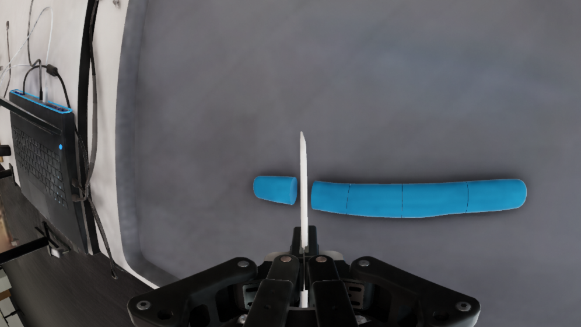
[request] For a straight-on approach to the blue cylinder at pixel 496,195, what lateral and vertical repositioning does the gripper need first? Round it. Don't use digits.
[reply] right by sixteen centimetres; up by one centimetre
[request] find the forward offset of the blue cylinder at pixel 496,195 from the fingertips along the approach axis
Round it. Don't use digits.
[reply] four centimetres
